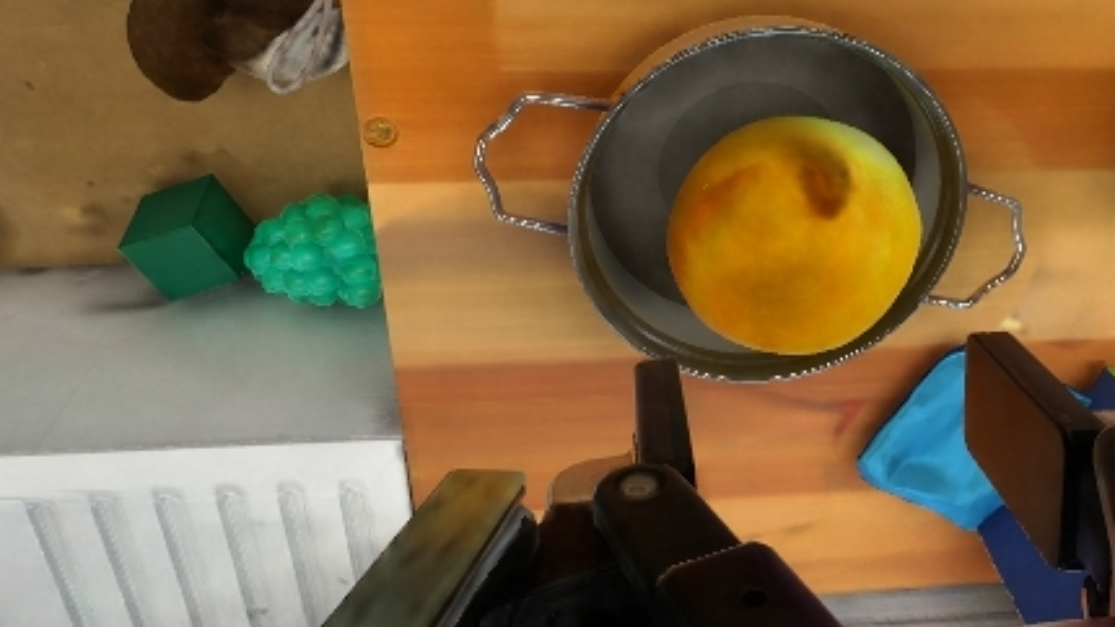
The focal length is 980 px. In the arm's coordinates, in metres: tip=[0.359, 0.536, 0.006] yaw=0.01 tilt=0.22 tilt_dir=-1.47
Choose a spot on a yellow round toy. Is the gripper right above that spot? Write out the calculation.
Yellow round toy: at (789, 247)
Where the gripper would land: (768, 235)
Error right in the image: about 0.004 m
Error up in the image: about -0.003 m
Image right, in the arm's axes = (cos(yaw), sin(yaw)) = (cos(0.01), sin(0.01)) = (1.000, 0.010)
Image up, in the arm's axes = (-sin(yaw), cos(yaw)) = (-0.010, 1.000)
Move = error right * image right + error up * image up = 0.004 * (1.000, 0.010) + (-0.003) * (-0.010, 1.000) = (0.004, -0.003) m
Target = tip + move = (0.359, 0.536) + (0.004, -0.003) = (0.363, 0.533) m
Distance to move = sqrt(0.004^2 + (-0.003)^2) = 0.005 m
Lined up (within 0.02 m)? 0.005 < 0.02, so yes
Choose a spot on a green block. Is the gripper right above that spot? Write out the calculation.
Green block: at (182, 234)
Where the gripper would land: (768, 235)
Error right in the image: about -0.182 m
Error up in the image: about -0.057 m
Image right, in the arm's axes = (cos(yaw), sin(yaw)) = (cos(0.01), sin(0.01)) = (1.000, 0.010)
Image up, in the arm's axes = (-sin(yaw), cos(yaw)) = (-0.010, 1.000)
Move = error right * image right + error up * image up = -0.182 * (1.000, 0.010) + (-0.057) * (-0.010, 1.000) = (-0.181, -0.059) m
Target = tip + move = (0.359, 0.536) + (-0.181, -0.059) = (0.178, 0.477) m
Distance to move = sqrt((-0.181)^2 + (-0.059)^2) = 0.190 m
Lined up (within 0.02 m)? 0.190 >= 0.02, so no
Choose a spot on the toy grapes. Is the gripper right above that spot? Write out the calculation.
Toy grapes: at (343, 244)
Where the gripper would land: (768, 235)
Error right in the image: about -0.128 m
Error up in the image: about -0.063 m
Image right, in the arm's axes = (cos(yaw), sin(yaw)) = (cos(0.01), sin(0.01)) = (1.000, 0.010)
Image up, in the arm's axes = (-sin(yaw), cos(yaw)) = (-0.010, 1.000)
Move = error right * image right + error up * image up = -0.128 * (1.000, 0.010) + (-0.063) * (-0.010, 1.000) = (-0.127, -0.064) m
Target = tip + move = (0.359, 0.536) + (-0.127, -0.064) = (0.232, 0.472) m
Distance to move = sqrt((-0.127)^2 + (-0.064)^2) = 0.142 m
Lined up (within 0.02 m)? 0.142 >= 0.02, so no
